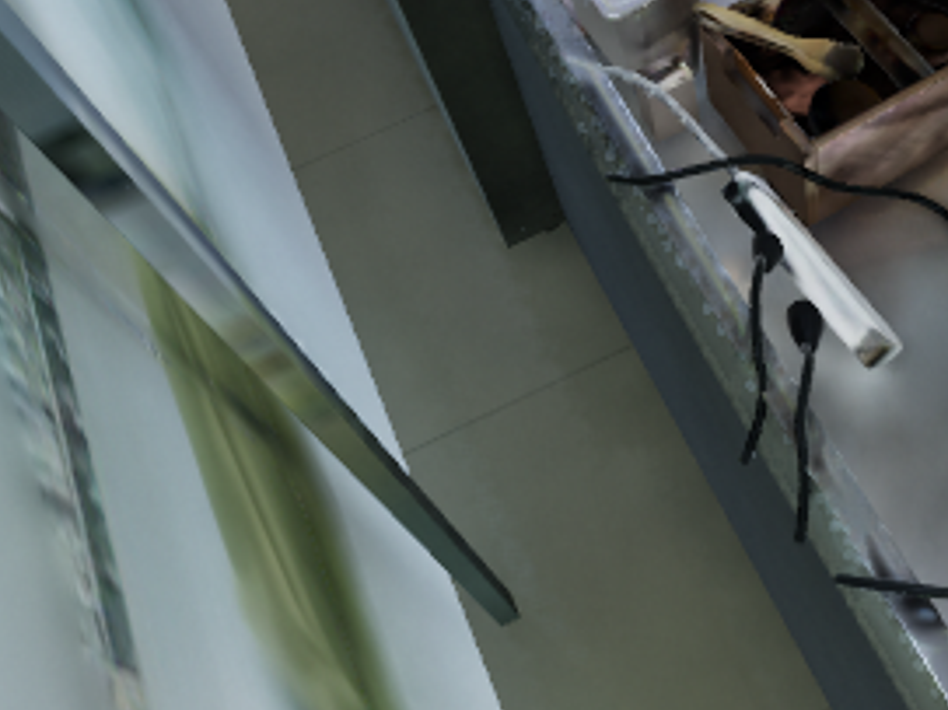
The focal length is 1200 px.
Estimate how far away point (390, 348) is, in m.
1.896
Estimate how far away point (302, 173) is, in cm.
209.3
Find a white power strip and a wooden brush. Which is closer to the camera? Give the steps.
White power strip: at (827, 278), depth ≈ 86.0 cm
Wooden brush: at (823, 57), depth ≈ 94.8 cm
Depths: 86.0 < 94.8
Closer to the camera: white power strip
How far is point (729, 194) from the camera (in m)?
0.888
